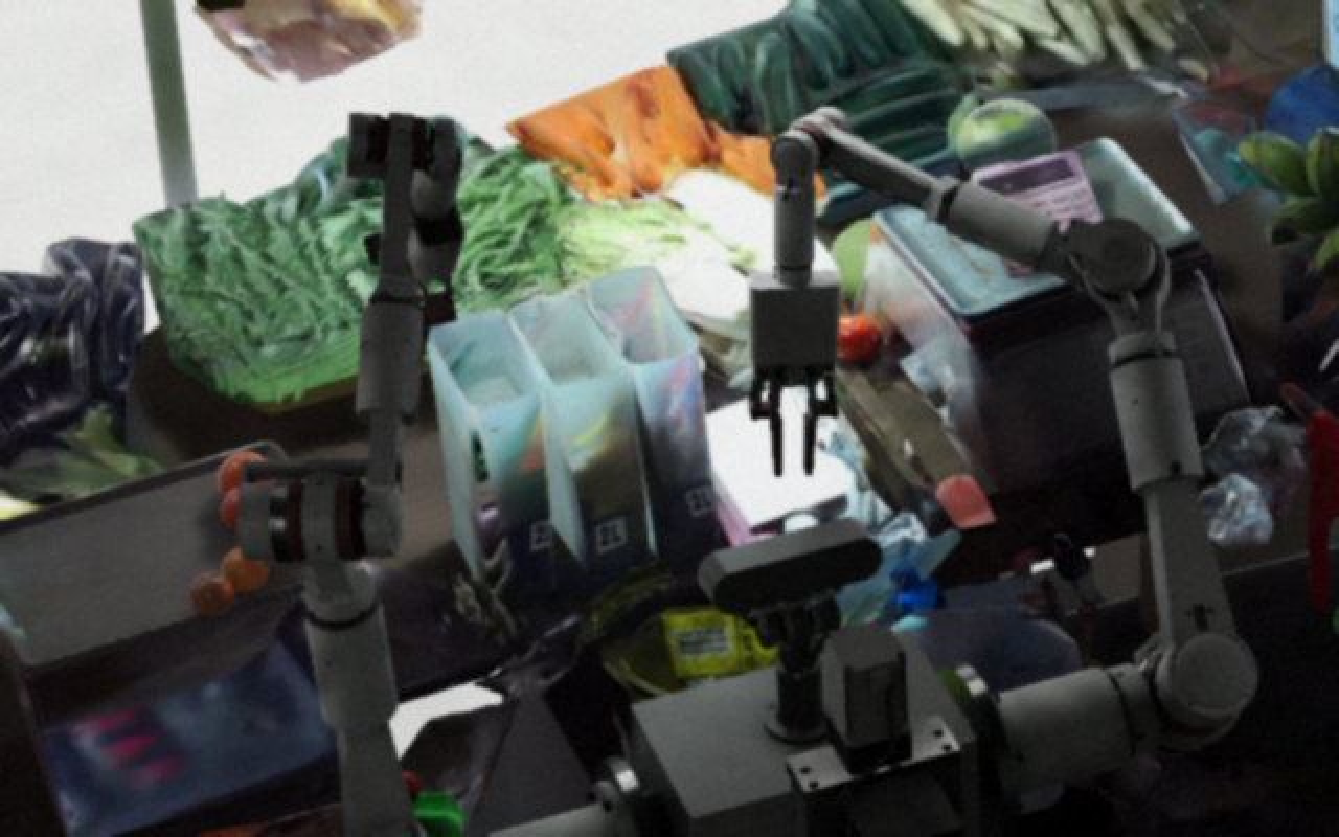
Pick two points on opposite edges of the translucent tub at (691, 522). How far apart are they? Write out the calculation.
Real span: about 29.3 cm
Edges: (627, 267), (702, 552)
Span in pixels = sqrt((702 - 627)^2 + (552 - 267)^2) = 295 px
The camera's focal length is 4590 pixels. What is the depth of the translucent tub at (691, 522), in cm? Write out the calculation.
Depth = focal length * real span / span in pixels = 4590 * 29.3 / 295 = 455.9 cm
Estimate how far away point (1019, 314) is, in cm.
446.1
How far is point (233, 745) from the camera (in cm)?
420.6
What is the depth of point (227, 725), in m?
4.209
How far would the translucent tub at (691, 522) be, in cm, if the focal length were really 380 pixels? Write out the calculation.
Depth = focal length * real span / span in pixels = 380 * 29.3 / 295 = 37.7 cm
